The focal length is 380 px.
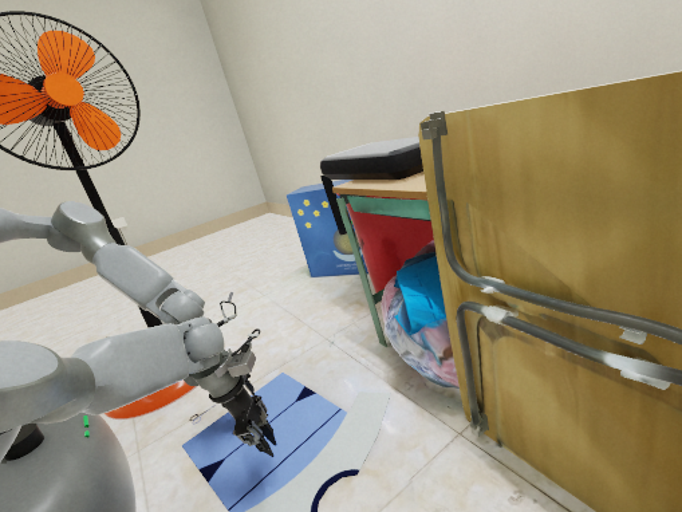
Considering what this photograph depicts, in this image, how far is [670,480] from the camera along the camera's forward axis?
0.48m

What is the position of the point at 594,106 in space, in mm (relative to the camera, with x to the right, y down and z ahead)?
(286, -168, 398)

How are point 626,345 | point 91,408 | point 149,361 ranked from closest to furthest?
point 626,345, point 91,408, point 149,361

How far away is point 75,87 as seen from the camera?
42.05 inches

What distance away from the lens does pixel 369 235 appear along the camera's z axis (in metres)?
1.31

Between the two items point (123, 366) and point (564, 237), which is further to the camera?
point (123, 366)

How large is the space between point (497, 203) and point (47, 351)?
605mm

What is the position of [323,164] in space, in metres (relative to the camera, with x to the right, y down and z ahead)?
(-0.046, -0.277, 1.127)

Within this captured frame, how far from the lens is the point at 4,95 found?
0.97 metres

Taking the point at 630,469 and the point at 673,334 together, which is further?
the point at 630,469

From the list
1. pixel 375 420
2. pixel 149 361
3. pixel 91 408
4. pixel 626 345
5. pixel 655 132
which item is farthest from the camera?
pixel 375 420

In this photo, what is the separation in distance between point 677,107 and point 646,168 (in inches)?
2.49

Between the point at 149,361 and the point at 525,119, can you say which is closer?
the point at 525,119

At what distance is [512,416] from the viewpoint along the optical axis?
70.3 cm

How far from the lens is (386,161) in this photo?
2.868ft

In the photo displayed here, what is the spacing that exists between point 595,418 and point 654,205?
342mm

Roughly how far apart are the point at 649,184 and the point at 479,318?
1.211ft

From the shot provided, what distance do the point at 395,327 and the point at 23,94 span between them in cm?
114.9

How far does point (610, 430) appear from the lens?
53.2 cm

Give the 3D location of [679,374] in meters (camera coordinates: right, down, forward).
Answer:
(0.377, 0.131, 0.396)

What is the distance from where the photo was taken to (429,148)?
64.3cm

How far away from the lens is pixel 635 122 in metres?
0.37

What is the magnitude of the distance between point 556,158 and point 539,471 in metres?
0.58
